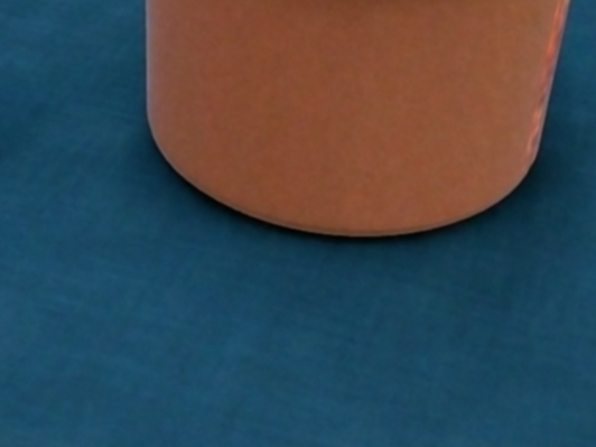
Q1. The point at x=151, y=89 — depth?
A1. The point at x=151, y=89 lies at roughly 23.0 centimeters from the camera.

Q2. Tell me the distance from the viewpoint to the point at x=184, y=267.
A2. The photo places the point at x=184, y=267 at a depth of 21.1 centimeters.

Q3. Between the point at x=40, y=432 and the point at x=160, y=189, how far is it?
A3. Measured point to point, the point at x=160, y=189 and the point at x=40, y=432 are 6.0 centimeters apart.

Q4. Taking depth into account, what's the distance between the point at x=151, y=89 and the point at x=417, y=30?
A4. distance from the point at x=151, y=89 to the point at x=417, y=30 is roughly 5.8 centimeters

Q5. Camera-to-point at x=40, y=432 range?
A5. The estimated depth of the point at x=40, y=432 from the camera is 18.1 centimeters.

